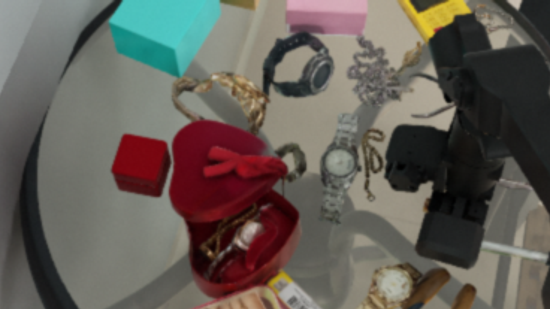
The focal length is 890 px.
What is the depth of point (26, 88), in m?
0.986
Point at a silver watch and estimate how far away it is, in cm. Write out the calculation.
Location: (332, 172)
Edge pixels: (319, 168), (361, 169)
Size in pixels = √((361 - 319)² + (169 - 168)²) = 42 px
Actual size ≈ 4.7 cm
Depth = focal length × actual size / size in pixels = 890 × 4.7 / 42 = 99.6 cm
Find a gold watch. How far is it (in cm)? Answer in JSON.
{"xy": [386, 285], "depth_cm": 96.4}
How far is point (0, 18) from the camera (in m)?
0.897
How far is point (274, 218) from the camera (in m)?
0.996
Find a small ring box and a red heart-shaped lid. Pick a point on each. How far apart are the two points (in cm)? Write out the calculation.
Small ring box: at (148, 157), depth ≈ 98.3 cm
Red heart-shaped lid: at (226, 169), depth ≈ 95.8 cm
Gap across the image ≈ 9.0 cm
Depth gap = 98.3 - 95.8 = 2.5 cm
Total distance = √(gap across the image² + depth gap²) = √(9.0² + 2.5²) = 9.3 cm
